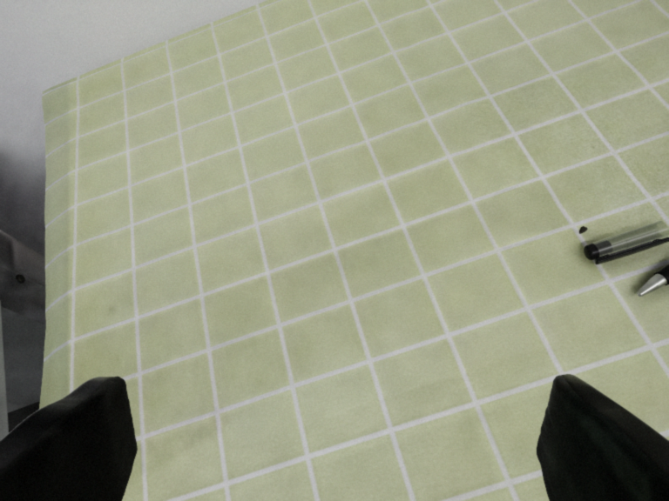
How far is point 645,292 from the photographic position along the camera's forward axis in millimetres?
249

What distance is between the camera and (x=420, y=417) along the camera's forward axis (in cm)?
25.0

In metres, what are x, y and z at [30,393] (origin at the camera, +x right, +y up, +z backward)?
(-0.662, -0.312, -1.018)

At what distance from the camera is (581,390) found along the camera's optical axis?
0.09 meters

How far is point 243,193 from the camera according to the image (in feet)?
1.14

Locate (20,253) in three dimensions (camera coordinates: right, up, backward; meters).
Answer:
(-0.340, -0.003, -0.506)

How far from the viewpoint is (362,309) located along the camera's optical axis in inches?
11.20

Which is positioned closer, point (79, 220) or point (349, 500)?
point (349, 500)

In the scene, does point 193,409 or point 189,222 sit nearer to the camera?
point 193,409

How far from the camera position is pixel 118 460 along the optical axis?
9.3 centimetres

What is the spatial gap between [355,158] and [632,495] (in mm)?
291

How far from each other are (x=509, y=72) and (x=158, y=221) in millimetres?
284

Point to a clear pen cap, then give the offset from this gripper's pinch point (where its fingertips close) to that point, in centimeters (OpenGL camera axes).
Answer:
(648, 237), offset (17.4, 4.1, -16.1)

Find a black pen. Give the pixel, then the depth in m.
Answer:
(656, 283), 0.249 m

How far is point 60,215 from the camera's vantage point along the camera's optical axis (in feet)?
1.25

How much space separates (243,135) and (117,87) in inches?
6.18

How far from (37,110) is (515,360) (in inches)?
19.88

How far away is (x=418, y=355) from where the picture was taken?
0.869 ft

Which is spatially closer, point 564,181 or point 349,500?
point 349,500
